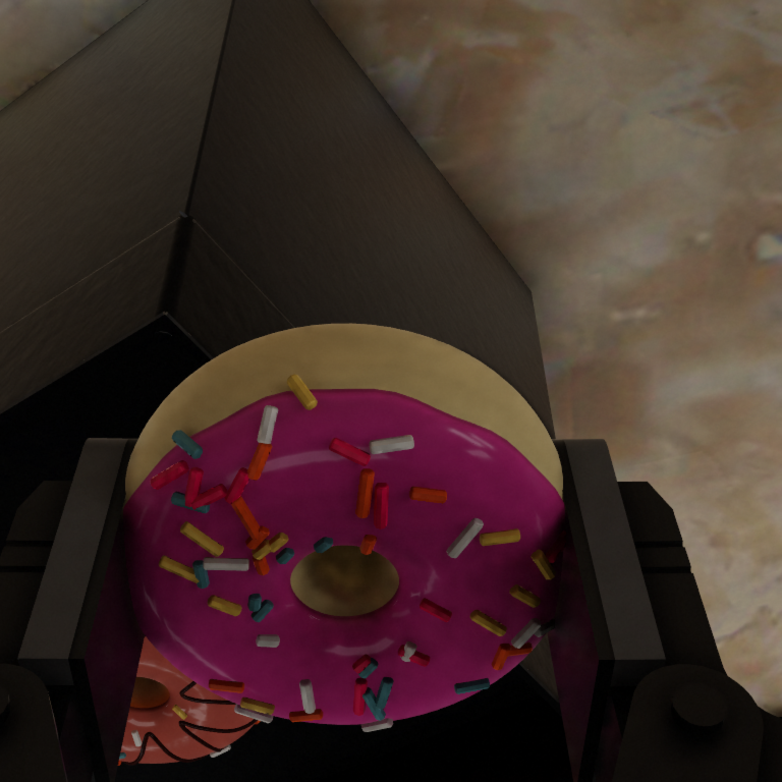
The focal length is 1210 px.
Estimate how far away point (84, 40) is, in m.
0.34
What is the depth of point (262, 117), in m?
0.26
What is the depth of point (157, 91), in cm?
26.6
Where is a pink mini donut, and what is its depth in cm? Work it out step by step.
Location: (422, 558)
Edges: (123, 527), (565, 527)
Size in pixels = 565 - 123 = 442 px
True size ≈ 5.0 cm
Depth = focal length × true size / size in pixels = 1210 × 5.0 / 442 = 13.7 cm
